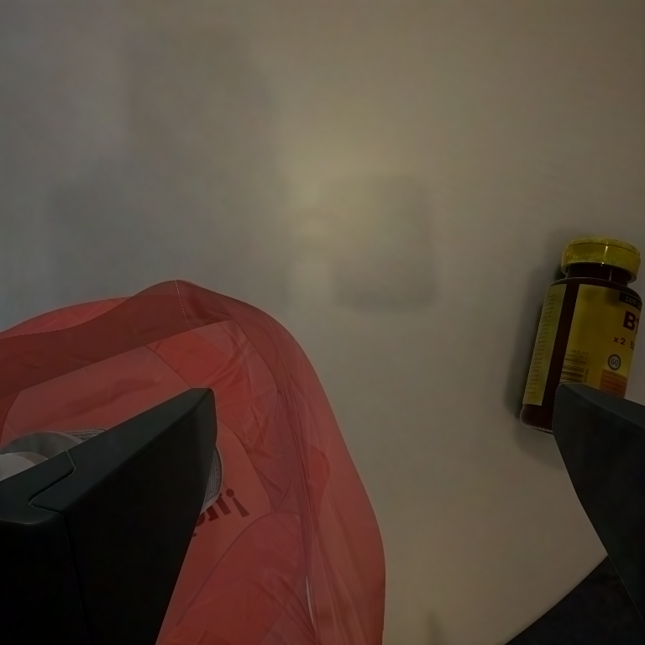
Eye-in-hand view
What's the camera's distance to pixel <177, 50>? about 14.9 inches
Range to pixel <14, 504>? about 2.4 inches
How far does pixel <451, 381> lie from the point of view of this shot? about 13.5 inches
Say the depth of pixel <73, 276>. about 14.1 inches
how far away is pixel <506, 102> from the camera in this shot about 14.5 inches
Could you estimate how far pixel <38, 236> is from the camera? about 14.2 inches
Please tell me the depth of pixel <323, 171> as seen from the camera. about 14.4 inches
